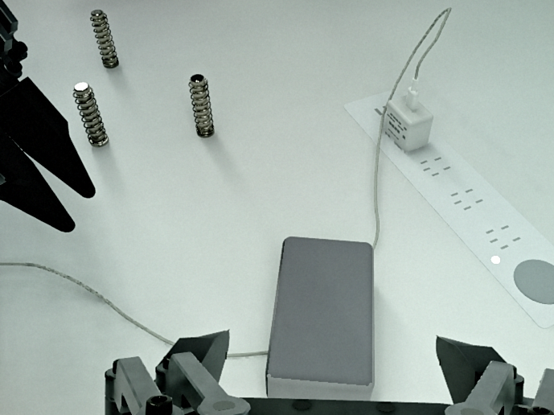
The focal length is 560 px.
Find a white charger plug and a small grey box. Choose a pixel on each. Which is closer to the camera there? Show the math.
White charger plug: at (403, 126), depth ≈ 46.7 cm
Small grey box: at (321, 328), depth ≈ 32.0 cm
Comparison: 32.0 < 46.7
Closer: small grey box
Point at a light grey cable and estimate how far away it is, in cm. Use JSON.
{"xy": [376, 211], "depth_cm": 42.7}
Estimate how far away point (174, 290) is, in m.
0.380
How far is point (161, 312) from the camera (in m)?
0.368
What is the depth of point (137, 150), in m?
0.481
